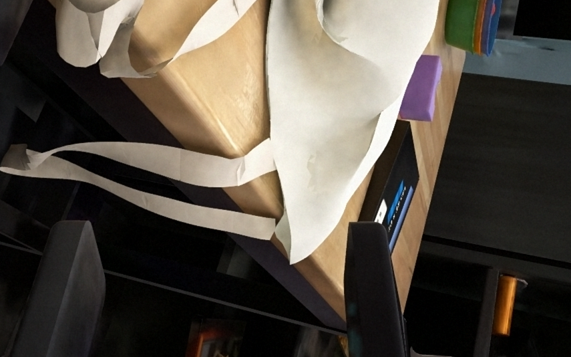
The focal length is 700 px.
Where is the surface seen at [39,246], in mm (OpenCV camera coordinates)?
(-460, 127, 1312)

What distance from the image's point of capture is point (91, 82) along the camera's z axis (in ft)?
1.434

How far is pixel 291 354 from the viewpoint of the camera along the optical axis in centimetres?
152.5

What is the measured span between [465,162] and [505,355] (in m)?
0.425

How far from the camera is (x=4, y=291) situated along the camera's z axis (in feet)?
5.751

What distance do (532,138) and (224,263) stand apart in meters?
0.746

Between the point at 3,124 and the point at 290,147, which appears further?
the point at 3,124

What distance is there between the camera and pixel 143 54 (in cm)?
33.8

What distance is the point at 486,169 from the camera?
5.053 feet

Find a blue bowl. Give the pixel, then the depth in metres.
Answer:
[489, 22], 1.038 metres

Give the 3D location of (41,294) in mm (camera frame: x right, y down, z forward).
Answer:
(-40, 19, 115)

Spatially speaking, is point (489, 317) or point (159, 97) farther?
point (489, 317)

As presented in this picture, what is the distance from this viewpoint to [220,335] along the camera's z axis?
1612 mm

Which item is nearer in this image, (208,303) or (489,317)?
(489,317)

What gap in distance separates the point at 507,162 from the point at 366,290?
1493mm

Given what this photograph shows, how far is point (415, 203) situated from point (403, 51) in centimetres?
70.3

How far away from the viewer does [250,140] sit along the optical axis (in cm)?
46.4

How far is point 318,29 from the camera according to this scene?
0.440 m

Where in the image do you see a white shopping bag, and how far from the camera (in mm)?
[328, 51], 452 mm
